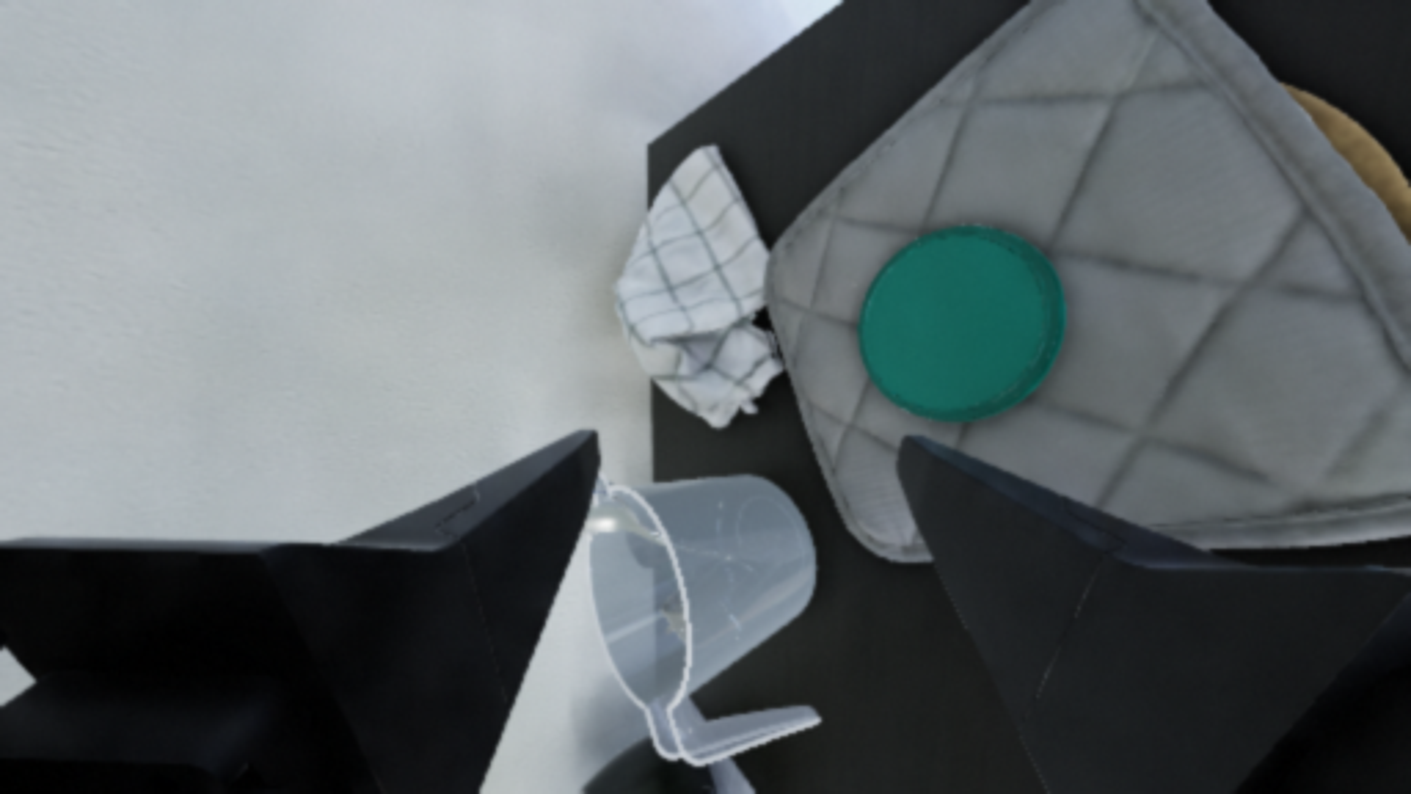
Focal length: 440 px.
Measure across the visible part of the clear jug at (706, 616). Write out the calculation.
Actual size: about 14.2 cm
Opposite edges: (595, 620), (798, 614)
Size in the image = sqrt((798 - 595)^2 + (620 - 614)^2) = 203 px
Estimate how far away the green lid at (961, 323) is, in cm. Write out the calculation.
Actual size: about 8.6 cm
Opposite edges: (961, 226), (961, 421)
Size in the image = 421 - 226 = 195 px
Distance from the camera = focal length * actual size / size in the image = 440 * 8.6 / 195 = 19.4 cm
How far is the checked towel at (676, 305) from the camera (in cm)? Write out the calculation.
Actual size: about 11.2 cm
Opposite edges: (623, 332), (766, 261)
Size in the image = sqrt((766 - 623)^2 + (332 - 261)^2) = 160 px
Distance from the camera = focal length * actual size / size in the image = 440 * 11.2 / 160 = 30.8 cm
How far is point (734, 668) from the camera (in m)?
0.384
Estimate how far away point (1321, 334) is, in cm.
12.1
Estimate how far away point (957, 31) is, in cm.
20.7
